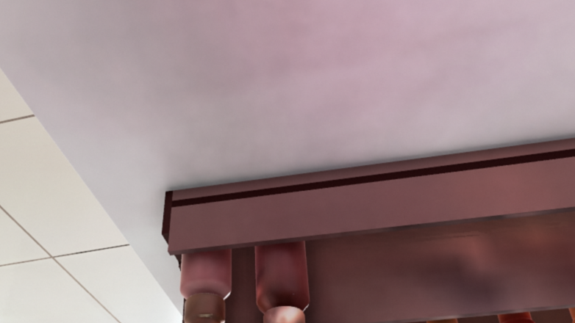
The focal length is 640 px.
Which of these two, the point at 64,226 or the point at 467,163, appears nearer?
the point at 467,163

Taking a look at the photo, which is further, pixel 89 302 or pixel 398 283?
pixel 89 302

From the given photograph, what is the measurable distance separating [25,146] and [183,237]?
1284mm

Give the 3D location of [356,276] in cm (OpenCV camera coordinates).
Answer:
(2.6, 4.3, 24.2)

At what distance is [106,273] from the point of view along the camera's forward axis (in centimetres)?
186.3

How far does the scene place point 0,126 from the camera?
4.407ft

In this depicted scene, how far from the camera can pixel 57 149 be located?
141.2 centimetres

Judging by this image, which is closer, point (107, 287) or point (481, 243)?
point (481, 243)

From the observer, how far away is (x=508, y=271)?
0.23m

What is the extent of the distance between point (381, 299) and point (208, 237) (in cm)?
6.7

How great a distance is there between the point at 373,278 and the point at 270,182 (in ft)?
0.17

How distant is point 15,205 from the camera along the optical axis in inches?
61.97

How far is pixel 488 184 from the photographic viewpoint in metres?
0.23

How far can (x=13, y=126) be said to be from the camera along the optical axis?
1345 millimetres

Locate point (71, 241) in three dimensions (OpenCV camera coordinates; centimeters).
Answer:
(-58.4, 21.6, 171.5)

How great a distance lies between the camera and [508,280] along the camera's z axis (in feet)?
0.76

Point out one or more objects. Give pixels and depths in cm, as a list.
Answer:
- small bottle [278,260]: 22.9 cm

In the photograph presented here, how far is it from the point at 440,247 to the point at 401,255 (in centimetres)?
1.5
